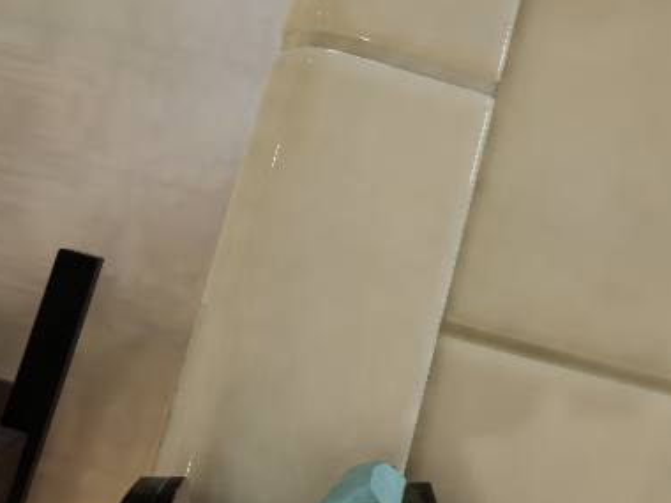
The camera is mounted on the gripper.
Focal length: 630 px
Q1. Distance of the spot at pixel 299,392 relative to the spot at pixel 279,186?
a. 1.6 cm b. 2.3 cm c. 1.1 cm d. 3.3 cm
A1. d

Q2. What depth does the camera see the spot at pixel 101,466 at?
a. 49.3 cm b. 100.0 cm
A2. b

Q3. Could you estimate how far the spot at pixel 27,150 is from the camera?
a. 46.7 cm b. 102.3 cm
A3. b

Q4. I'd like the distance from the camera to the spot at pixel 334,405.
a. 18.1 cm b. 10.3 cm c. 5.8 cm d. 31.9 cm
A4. b

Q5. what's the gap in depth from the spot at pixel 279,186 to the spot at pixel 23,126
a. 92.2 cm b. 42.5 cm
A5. a

